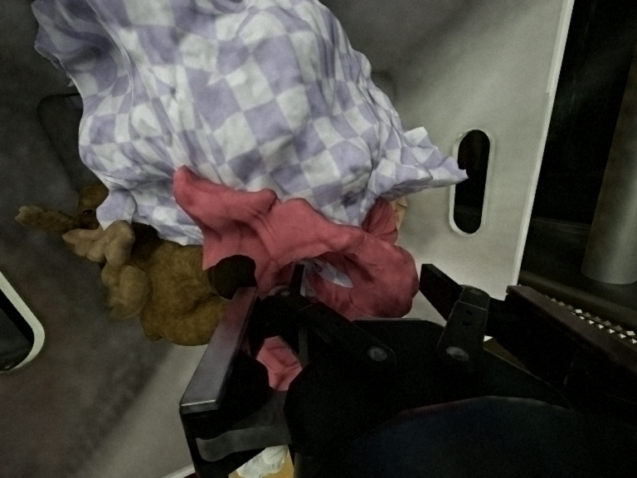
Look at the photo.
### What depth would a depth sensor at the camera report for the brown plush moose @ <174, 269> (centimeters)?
15.8 cm

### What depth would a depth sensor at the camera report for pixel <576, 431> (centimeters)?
3.0 cm

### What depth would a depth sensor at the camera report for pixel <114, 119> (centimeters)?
12.1 cm

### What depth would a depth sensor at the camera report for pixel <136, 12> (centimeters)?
8.2 cm

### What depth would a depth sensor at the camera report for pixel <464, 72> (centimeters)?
18.5 cm

